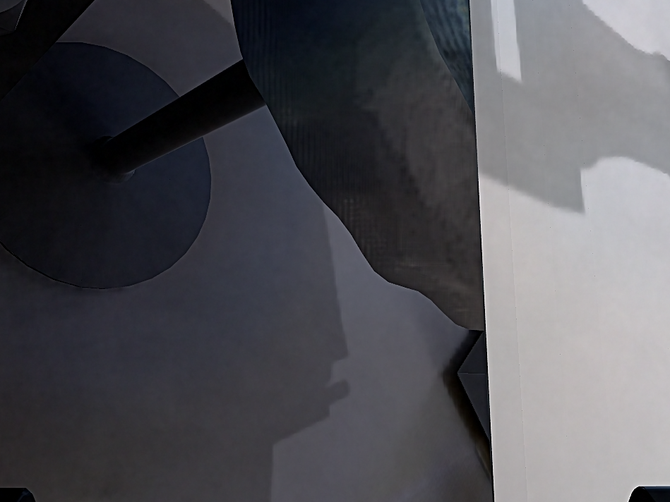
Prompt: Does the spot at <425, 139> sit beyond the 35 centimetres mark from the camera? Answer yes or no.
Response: No.

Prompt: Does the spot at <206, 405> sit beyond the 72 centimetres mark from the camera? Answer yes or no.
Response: Yes.

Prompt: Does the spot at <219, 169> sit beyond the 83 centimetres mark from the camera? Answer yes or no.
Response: Yes.

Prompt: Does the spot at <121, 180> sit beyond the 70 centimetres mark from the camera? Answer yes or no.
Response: Yes.

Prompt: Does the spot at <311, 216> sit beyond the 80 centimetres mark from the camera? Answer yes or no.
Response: Yes.

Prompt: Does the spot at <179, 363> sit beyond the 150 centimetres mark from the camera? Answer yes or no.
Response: No.

